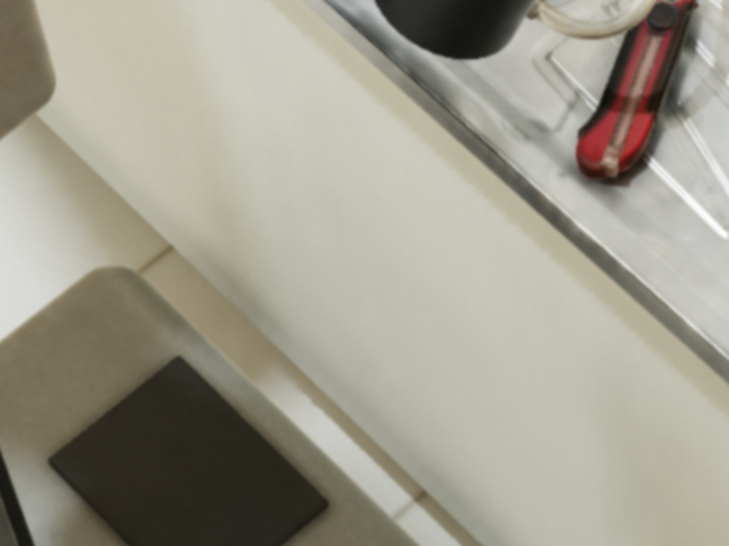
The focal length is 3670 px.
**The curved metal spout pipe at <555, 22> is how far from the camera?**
2.39 metres

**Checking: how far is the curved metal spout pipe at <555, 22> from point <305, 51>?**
0.37 metres

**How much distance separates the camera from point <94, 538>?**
3.08 metres

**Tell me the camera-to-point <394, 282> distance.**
2.89 metres

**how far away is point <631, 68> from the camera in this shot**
2.48 metres

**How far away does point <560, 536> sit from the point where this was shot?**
2.97 metres

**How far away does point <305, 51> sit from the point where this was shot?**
2.71 metres

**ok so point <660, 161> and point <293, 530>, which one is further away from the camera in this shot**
Point <293, 530>

